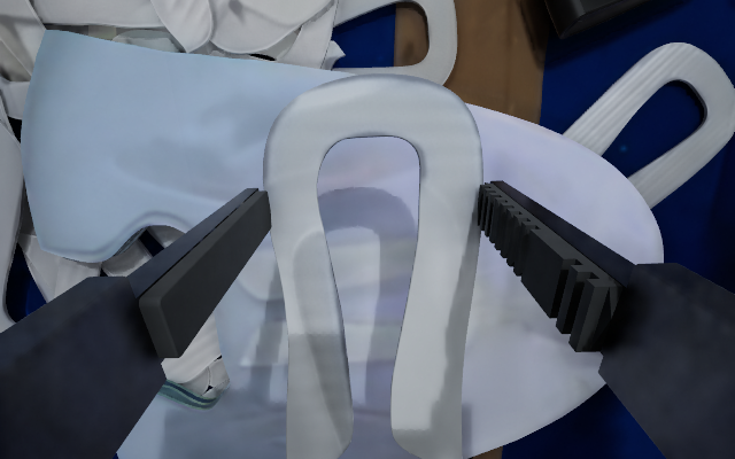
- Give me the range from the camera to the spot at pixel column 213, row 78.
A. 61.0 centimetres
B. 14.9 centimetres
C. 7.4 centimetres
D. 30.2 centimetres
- B
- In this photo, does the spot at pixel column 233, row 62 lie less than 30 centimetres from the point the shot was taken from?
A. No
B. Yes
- B
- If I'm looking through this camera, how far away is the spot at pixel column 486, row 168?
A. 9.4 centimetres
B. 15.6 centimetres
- B
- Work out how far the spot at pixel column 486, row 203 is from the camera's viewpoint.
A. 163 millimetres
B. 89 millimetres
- B
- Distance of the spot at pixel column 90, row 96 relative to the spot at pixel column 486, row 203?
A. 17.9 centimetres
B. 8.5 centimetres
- A
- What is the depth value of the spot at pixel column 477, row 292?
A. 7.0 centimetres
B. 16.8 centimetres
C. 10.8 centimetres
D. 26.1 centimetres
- B
